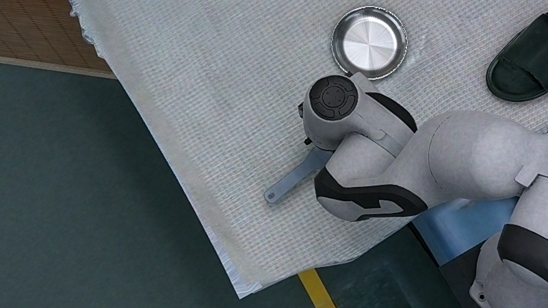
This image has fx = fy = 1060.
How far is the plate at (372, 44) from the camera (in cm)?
191.1
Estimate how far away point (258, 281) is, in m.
1.910
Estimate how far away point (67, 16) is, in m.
2.280
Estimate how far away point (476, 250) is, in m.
1.879
